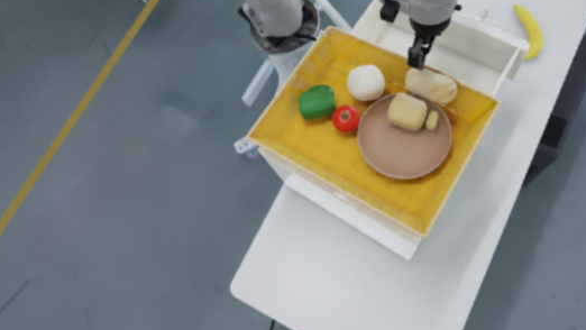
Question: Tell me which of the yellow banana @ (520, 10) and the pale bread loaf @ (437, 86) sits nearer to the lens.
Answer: the pale bread loaf

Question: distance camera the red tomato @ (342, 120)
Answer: 97 centimetres

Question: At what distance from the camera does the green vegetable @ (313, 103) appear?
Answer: 99 centimetres

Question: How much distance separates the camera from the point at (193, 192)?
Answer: 222 centimetres

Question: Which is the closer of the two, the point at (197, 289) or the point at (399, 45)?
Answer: the point at (399, 45)

